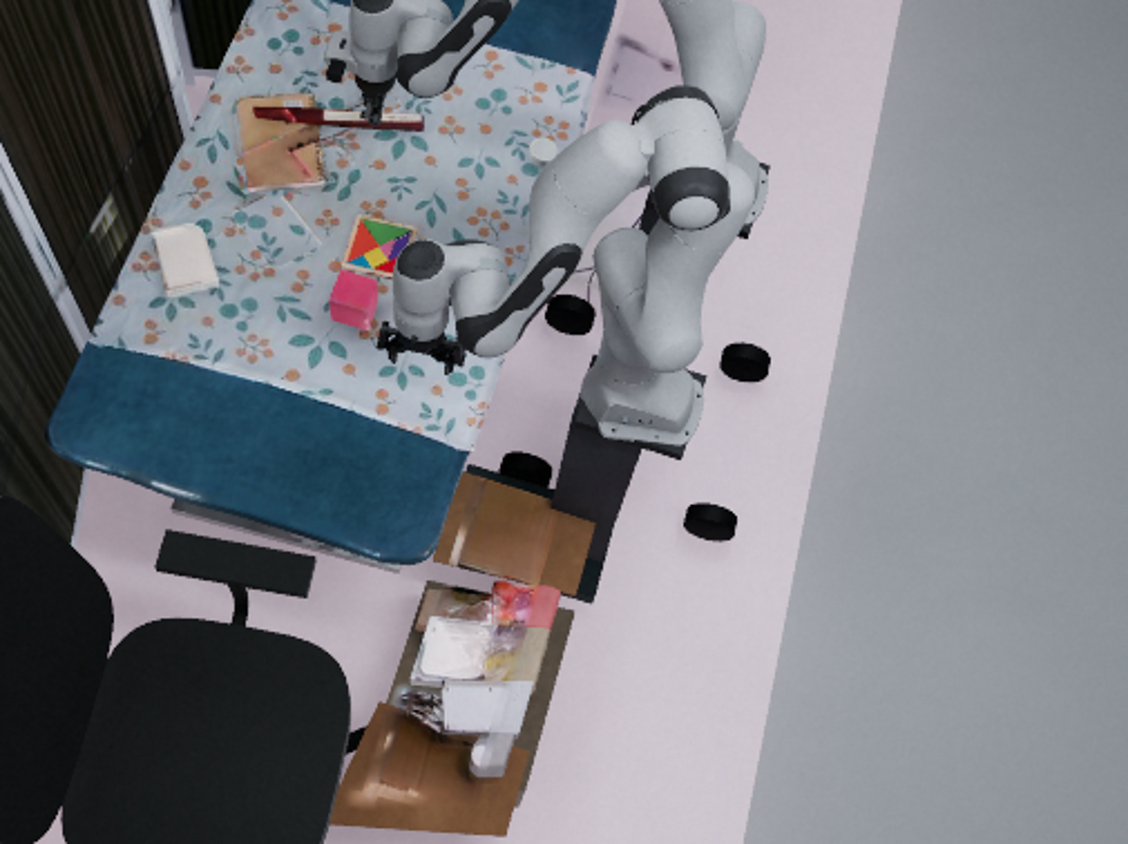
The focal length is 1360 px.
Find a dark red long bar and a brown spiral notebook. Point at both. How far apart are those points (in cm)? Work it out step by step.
Dark red long bar: at (289, 117), depth ≈ 263.2 cm
Brown spiral notebook: at (298, 157), depth ≈ 261.7 cm
Gap in the image plane ≈ 8.4 cm
Depth gap = 263.2 − 261.7 = 1.5 cm
Straight-line distance = √(gap in the image plane² + depth gap²) = √(8.4² + 1.5²) = 8.5 cm
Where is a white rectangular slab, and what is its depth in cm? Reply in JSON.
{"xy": [186, 248], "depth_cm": 250.7}
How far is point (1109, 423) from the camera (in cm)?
341.0
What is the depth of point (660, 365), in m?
2.119
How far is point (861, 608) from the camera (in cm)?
314.8
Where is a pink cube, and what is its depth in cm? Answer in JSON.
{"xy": [345, 298], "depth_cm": 243.6}
